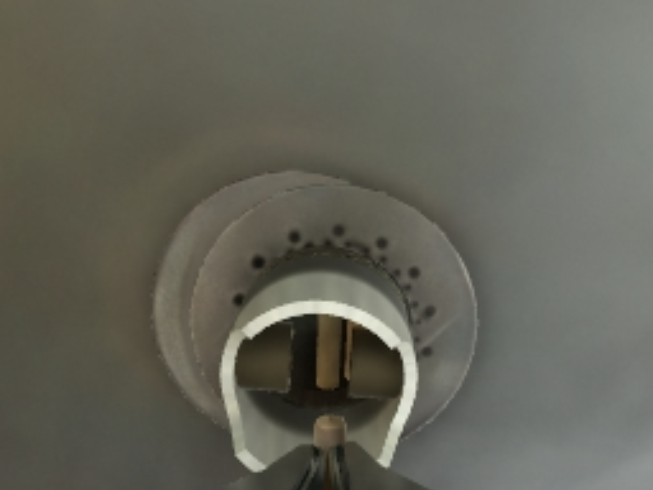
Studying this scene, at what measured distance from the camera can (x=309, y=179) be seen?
0.275m

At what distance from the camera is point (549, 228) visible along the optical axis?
0.910ft

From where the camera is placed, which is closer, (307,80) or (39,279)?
(307,80)

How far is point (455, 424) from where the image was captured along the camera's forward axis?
297 mm

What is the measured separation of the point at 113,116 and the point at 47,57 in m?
0.027

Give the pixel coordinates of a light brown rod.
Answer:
(332,333)

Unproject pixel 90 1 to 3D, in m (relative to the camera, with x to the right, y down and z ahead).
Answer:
(-0.073, -0.075, 0.267)

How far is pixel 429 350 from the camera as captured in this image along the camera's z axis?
28.5 centimetres

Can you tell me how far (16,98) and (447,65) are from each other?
13.7 cm

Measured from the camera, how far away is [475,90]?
267mm

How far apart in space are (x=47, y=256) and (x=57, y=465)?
7.8 centimetres

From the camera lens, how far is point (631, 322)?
28.4cm

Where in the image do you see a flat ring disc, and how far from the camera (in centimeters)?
(343, 223), 27.6 centimeters

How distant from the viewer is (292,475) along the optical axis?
163 mm

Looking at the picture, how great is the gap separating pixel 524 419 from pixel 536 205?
76 millimetres

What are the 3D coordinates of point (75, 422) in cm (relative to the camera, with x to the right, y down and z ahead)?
(-8.8, 6.2, 30.5)

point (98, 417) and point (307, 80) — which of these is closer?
point (307, 80)

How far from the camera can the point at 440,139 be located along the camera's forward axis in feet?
0.891
